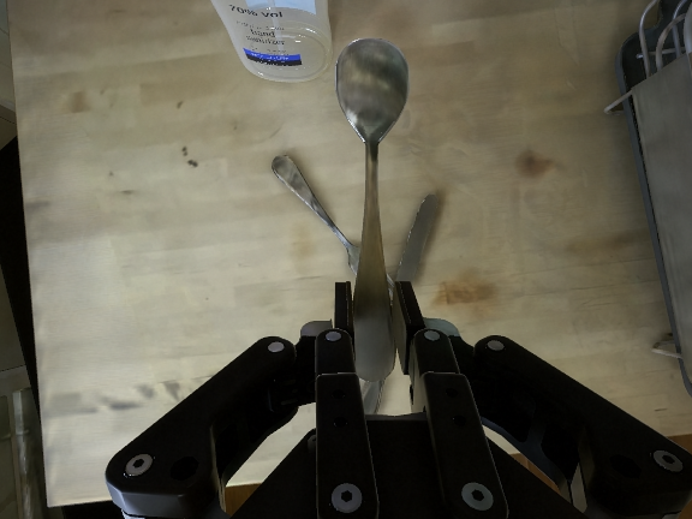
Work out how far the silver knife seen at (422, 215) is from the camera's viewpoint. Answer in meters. The camera is 0.424 m from the silver knife seen at (422, 215).
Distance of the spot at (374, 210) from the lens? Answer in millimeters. The depth is 186 mm.
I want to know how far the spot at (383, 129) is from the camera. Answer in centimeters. Estimated at 18.8 cm.
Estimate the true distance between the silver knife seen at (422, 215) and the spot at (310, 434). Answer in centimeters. They're about 34.6 cm apart.
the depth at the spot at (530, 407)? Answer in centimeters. Roughly 12.5 cm from the viewpoint.
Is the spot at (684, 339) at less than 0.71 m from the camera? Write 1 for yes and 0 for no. 1
